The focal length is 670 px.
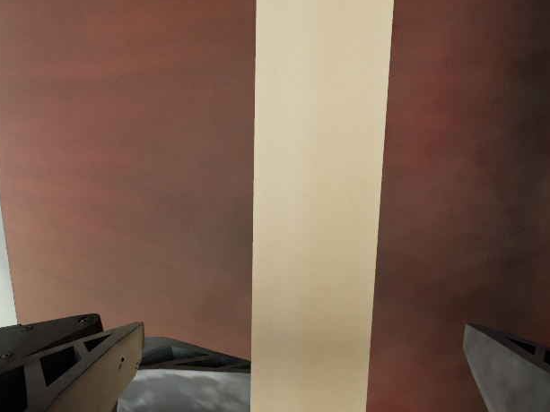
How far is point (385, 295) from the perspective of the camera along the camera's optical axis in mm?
301

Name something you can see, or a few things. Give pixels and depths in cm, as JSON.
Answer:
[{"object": "light wooden stand", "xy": [346, 77], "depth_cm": 9.6}]

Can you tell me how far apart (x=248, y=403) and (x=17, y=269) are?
1.590 feet

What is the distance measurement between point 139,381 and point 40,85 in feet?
1.264

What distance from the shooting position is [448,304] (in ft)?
0.912

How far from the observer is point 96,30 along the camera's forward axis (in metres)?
0.433

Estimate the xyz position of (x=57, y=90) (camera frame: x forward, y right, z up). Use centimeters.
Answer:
(48.5, -15.7, 8.4)

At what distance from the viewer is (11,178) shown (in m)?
0.574

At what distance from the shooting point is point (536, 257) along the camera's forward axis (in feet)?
0.809

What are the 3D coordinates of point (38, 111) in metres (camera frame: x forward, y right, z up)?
(0.514, -0.182, 0.073)

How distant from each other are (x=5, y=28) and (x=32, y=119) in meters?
0.076

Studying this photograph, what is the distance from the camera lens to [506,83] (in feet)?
0.795

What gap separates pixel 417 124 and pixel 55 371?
0.209 m

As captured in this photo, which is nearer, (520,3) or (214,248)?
(520,3)

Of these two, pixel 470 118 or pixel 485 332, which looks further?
pixel 470 118

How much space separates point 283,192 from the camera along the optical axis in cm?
10.1

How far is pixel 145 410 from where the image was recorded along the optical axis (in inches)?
6.81
